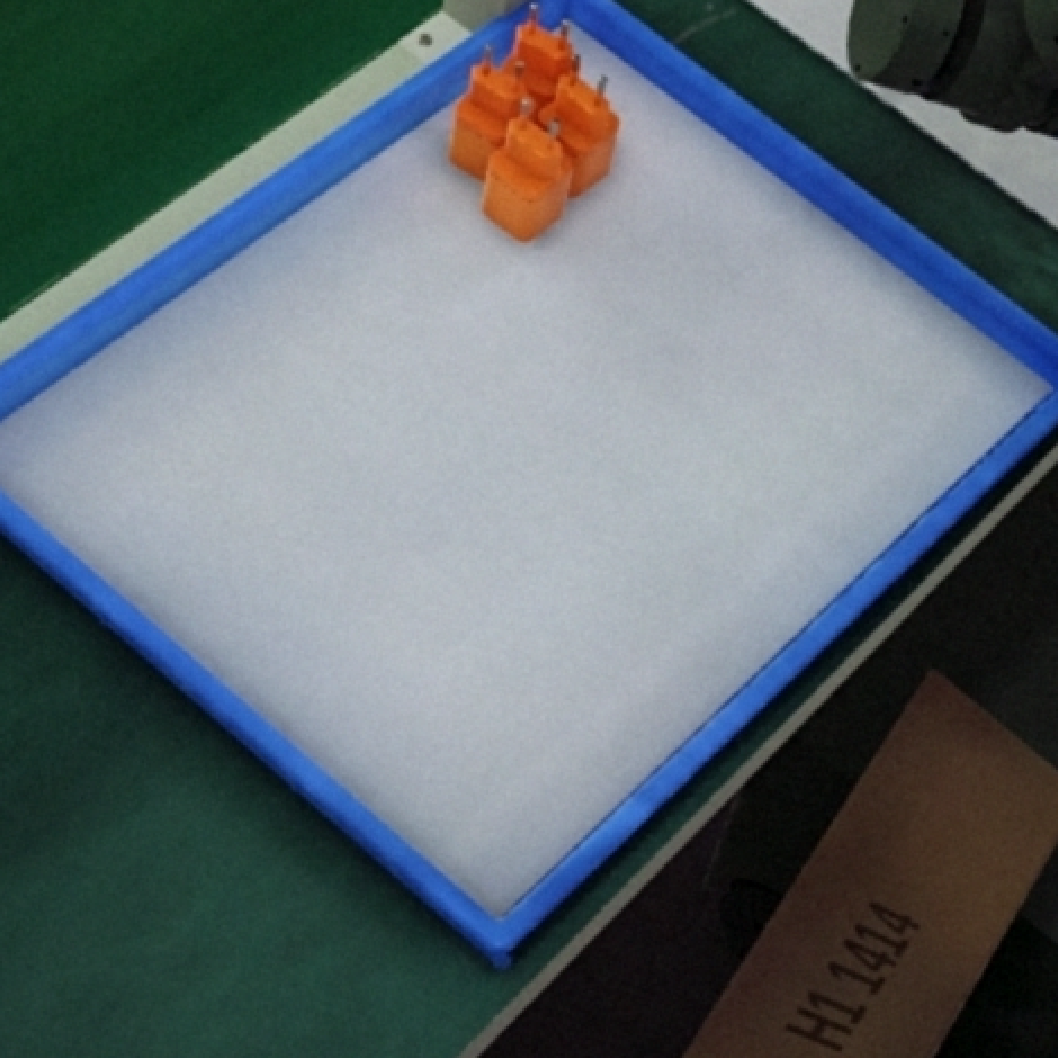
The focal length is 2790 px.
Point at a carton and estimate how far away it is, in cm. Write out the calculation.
Position in the image: (926, 883)
Opposite edges: (781, 903), (956, 1015)
Apparent size = √((956 − 781)² + (1015 − 903)²) = 208 px
Physical size ≈ 10.9 cm
Distance = focal length × physical size / apparent size = 2790 × 10.9 / 208 = 146.2 cm
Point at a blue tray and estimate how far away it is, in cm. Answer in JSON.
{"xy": [262, 217], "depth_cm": 133.5}
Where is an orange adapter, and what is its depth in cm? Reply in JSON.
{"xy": [539, 163], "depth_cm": 133.4}
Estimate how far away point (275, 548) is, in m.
1.239
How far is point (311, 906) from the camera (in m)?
1.152
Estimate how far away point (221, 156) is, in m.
1.384
